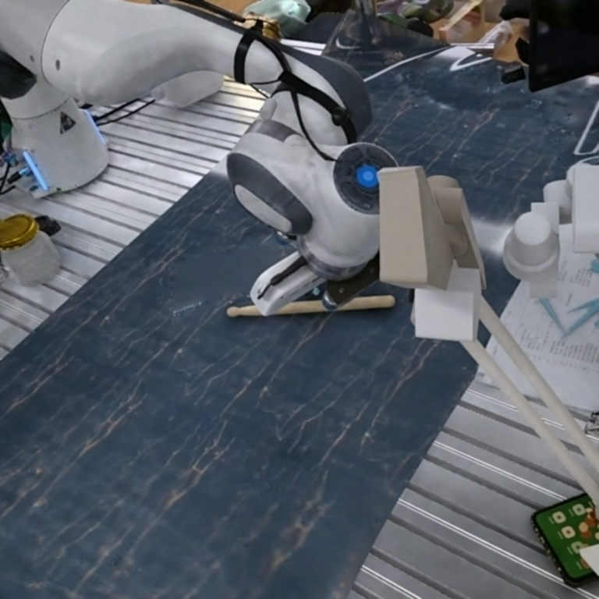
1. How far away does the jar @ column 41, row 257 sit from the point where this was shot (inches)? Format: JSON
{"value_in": 43.3}
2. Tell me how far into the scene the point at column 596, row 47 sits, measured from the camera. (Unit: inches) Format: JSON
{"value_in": 35.1}
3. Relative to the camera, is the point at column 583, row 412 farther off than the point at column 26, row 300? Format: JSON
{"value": false}
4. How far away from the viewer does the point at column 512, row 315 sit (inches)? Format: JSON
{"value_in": 35.1}
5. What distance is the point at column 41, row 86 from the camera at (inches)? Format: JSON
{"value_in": 46.7}
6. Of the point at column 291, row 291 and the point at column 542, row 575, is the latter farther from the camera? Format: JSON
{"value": false}
